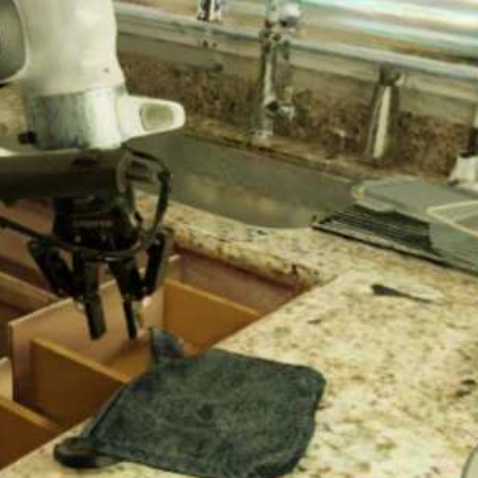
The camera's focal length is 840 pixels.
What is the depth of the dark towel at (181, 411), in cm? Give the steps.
Real size ≈ 19.3 cm
Opposite edges: (103, 404), (314, 423)
Size in pixels = √((314 − 103)² + (423 − 404)²) = 212 px
Depth = focal length × real size ÷ size in pixels = 840 × 19.3 ÷ 212 = 76.5 cm
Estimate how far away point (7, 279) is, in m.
1.528
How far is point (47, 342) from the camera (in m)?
1.046
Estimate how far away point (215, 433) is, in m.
0.741
